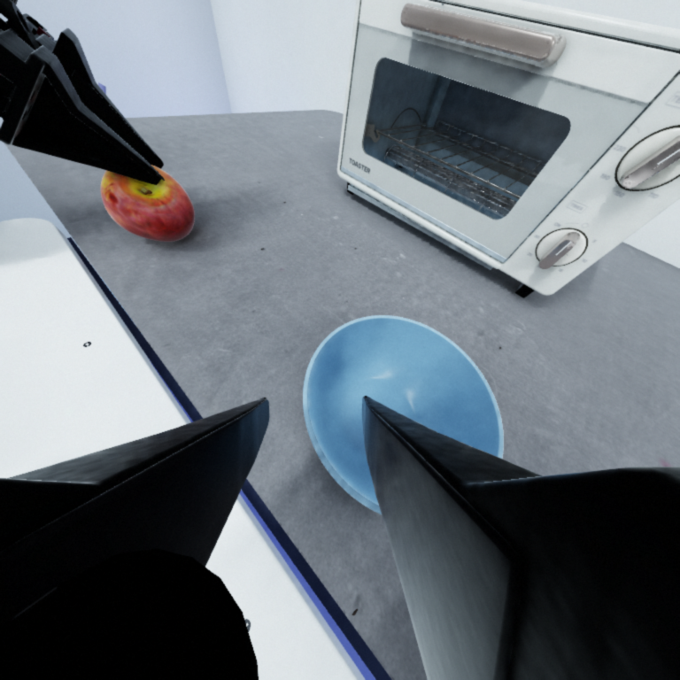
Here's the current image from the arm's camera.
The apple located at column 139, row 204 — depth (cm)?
Approx. 19.9 centimetres
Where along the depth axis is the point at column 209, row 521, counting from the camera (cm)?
Approx. 5.2 centimetres
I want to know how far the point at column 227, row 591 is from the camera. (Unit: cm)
Approx. 1.1 centimetres
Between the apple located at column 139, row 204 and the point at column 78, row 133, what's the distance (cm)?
Approx. 4.9 centimetres
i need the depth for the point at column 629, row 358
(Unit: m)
Approx. 0.261 metres
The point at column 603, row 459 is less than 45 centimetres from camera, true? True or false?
True
